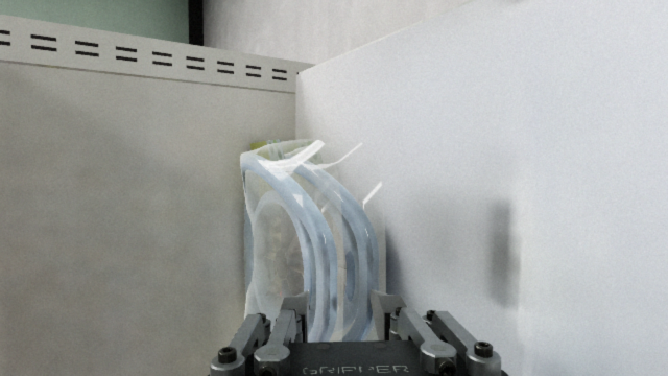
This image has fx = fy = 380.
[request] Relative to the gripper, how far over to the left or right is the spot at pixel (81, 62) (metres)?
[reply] left: 0.187
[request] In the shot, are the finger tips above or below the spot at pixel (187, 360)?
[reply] Above.
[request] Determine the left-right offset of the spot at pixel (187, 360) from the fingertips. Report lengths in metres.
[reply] left: 0.129
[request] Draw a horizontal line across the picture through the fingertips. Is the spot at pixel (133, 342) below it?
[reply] Yes.
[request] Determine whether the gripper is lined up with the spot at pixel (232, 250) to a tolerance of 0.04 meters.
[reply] No.
